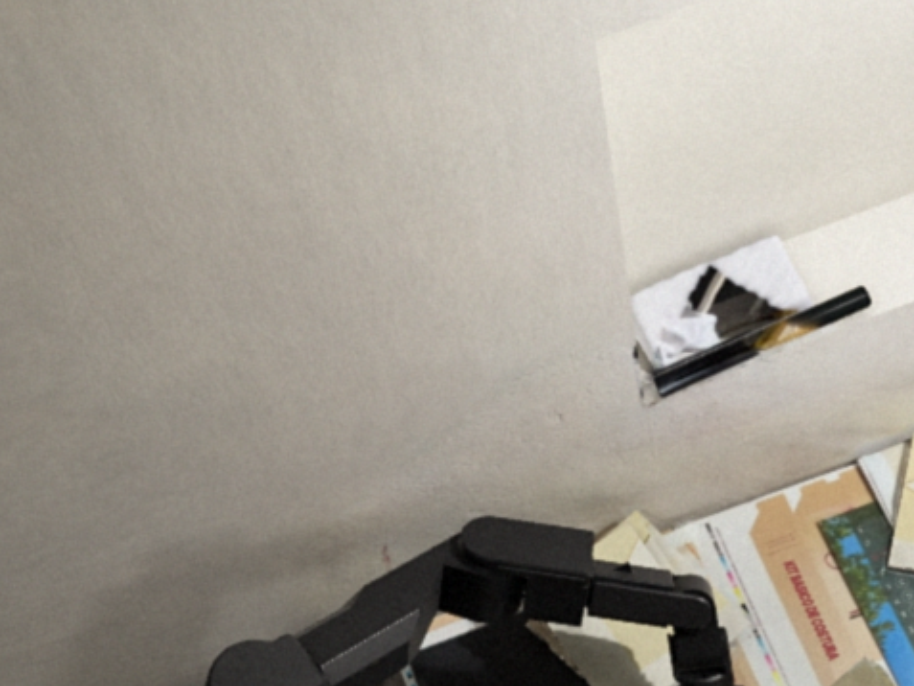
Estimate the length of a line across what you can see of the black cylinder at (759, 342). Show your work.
Real size ≈ 30.1 cm
Edges: (655, 388), (869, 294)
Size in the image = √((869 − 655)² + (388 − 294)²) = 234 px
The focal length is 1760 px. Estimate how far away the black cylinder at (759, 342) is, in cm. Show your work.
Depth = focal length × real size ÷ size in the image = 1760 × 30.1 ÷ 234 = 226.4 cm
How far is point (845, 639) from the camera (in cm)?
239.8
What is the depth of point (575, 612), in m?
2.179
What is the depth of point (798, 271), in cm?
233.3
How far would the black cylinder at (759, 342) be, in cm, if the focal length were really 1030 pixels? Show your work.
Depth = focal length × real size ÷ size in the image = 1030 × 30.1 ÷ 234 = 132.5 cm
